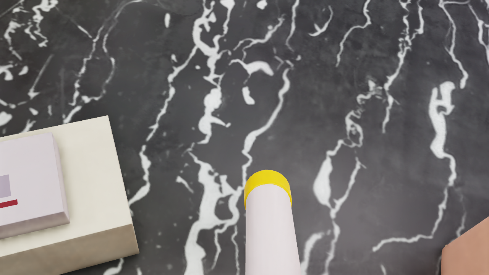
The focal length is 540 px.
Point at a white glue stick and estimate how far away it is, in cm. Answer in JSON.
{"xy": [272, 253], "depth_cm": 11.8}
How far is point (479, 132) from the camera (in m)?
0.31
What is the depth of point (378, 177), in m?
0.29
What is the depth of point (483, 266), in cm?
22.3
